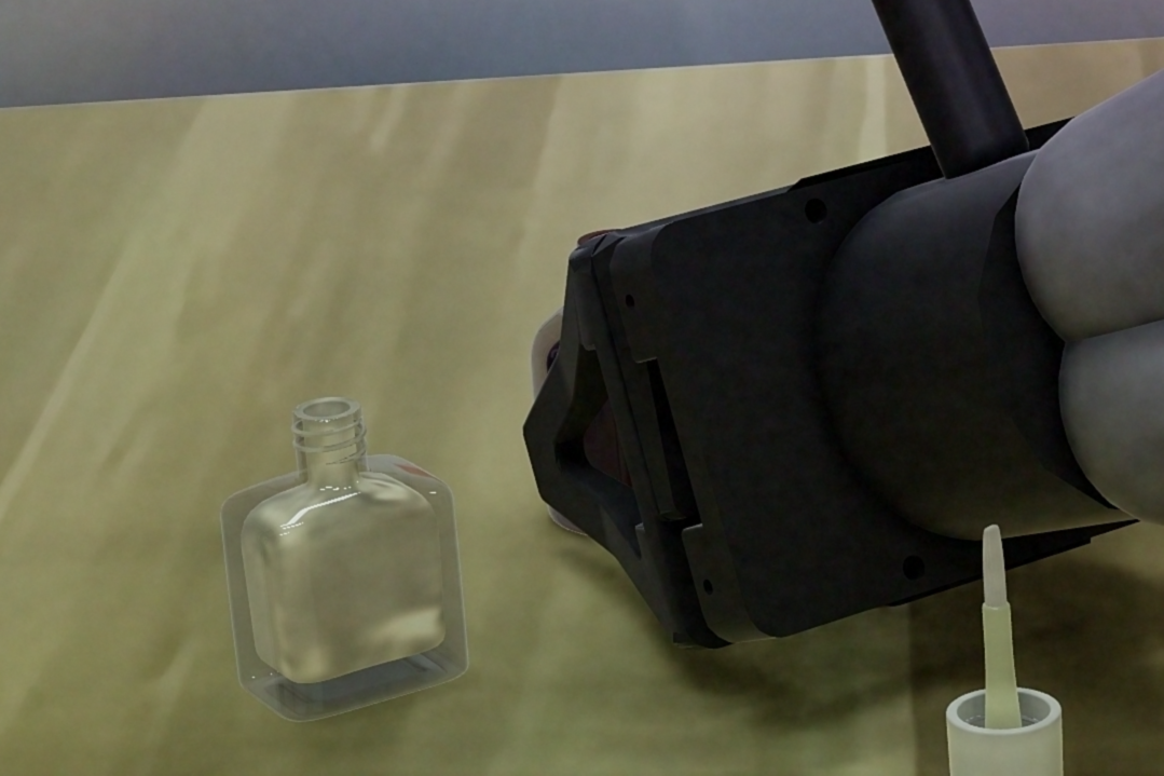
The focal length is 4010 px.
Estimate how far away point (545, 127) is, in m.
0.977
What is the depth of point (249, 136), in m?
0.992
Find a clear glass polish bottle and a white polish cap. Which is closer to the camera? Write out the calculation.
Clear glass polish bottle: pixel (394, 613), depth ≈ 64.8 cm
White polish cap: pixel (1025, 737), depth ≈ 55.0 cm
Depths: 55.0 < 64.8
Answer: white polish cap
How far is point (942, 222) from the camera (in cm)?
59.3
